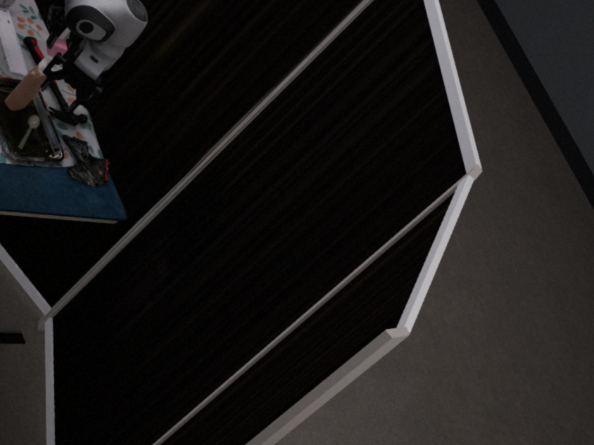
What is the direct line distance between the dark grey glove at (91, 164) and the rectangular tray at (13, 132)?

The actual distance between the dark grey glove at (91, 164) and the rectangular tray at (13, 132) is close to 0.22 meters.

Can you measure the surface at (78, 65) to the brown bottle at (30, 84)?

The actual distance between the surface at (78, 65) and the brown bottle at (30, 84) is close to 0.42 meters.

I need the actual distance from the surface at (191, 29) to the surface at (386, 188), not the on-screen one.

The vector from the surface at (191, 29) to the surface at (386, 188) has a length of 0.89 meters.

